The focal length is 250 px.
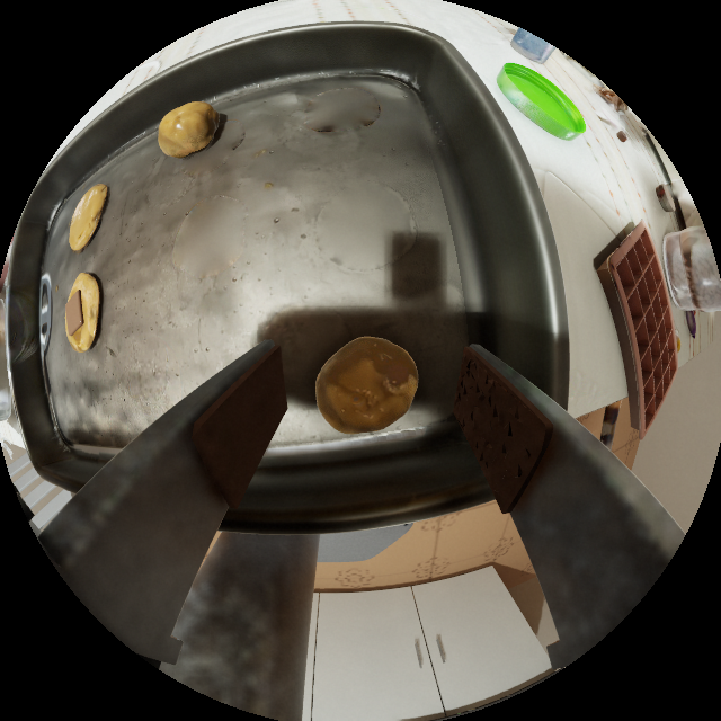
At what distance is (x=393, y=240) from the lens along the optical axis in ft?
0.40

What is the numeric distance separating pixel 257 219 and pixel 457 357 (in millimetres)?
133

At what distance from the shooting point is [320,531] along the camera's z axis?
0.08 metres

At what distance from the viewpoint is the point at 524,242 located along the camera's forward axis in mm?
83

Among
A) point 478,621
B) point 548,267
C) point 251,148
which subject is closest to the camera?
point 548,267

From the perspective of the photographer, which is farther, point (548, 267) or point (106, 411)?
point (106, 411)

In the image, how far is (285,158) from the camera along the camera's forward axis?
0.368ft

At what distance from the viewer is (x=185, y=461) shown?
0.04 meters

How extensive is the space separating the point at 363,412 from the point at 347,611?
144.8 centimetres

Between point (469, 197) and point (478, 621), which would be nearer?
point (469, 197)

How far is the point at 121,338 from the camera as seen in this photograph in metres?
0.12

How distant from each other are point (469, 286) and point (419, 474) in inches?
3.90

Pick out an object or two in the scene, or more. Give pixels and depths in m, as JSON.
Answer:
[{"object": "ice cube tray", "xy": [637, 277], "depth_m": 0.117}, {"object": "tan dough disc", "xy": [81, 330], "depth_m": 0.105}, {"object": "dough ball", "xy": [361, 390], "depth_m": 0.098}]

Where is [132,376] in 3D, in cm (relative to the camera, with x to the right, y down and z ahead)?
(-15.1, 1.1, 12.0)

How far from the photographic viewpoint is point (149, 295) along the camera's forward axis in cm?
11.6

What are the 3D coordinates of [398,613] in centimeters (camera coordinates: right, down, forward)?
(18.7, 125.3, 80.6)

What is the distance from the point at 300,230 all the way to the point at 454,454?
0.14 meters

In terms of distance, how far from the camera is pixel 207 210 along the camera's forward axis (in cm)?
11.3
